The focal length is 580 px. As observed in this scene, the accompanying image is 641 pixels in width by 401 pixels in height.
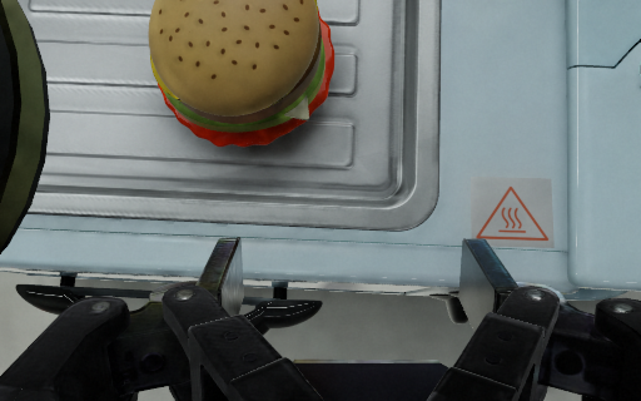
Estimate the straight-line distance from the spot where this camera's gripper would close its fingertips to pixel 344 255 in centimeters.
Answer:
5.6

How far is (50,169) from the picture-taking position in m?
0.26

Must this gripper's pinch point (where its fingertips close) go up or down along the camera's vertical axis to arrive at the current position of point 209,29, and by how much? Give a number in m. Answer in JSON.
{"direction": "up", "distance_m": 0.080}

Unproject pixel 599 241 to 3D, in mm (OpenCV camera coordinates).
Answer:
(116, 17, 243)

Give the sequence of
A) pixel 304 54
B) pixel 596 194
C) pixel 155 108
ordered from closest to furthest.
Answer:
pixel 304 54 → pixel 596 194 → pixel 155 108

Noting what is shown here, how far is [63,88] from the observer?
27.0 cm

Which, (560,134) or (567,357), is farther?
(560,134)

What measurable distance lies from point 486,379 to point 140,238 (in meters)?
0.18

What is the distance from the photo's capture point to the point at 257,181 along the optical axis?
26.2cm

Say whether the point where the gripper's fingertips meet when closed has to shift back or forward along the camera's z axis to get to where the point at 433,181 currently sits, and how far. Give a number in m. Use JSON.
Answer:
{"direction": "forward", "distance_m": 0.058}

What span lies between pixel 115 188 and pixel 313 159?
0.294 ft

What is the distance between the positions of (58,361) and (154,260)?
0.451 feet

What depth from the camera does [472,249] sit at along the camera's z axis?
0.568 ft

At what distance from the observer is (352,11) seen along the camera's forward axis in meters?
0.28

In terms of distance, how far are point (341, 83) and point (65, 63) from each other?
128 millimetres

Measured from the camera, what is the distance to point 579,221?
245 mm

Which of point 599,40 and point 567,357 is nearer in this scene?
point 567,357

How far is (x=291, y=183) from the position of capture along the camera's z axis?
26.2 centimetres

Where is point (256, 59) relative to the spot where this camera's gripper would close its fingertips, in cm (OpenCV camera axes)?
(-3.3, -7.0, 1.7)

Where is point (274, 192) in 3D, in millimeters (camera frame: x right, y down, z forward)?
(-20, -4, 262)

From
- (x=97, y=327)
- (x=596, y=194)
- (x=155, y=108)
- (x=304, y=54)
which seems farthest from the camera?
(x=155, y=108)

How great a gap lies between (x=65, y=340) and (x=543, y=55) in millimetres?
229

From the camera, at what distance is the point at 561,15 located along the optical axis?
0.27 metres

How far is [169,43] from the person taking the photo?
213mm

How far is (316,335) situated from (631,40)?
28.5 cm

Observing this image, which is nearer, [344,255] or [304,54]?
[304,54]

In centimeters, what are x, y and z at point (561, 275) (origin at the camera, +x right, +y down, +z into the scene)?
(10.2, 3.1, 24.7)
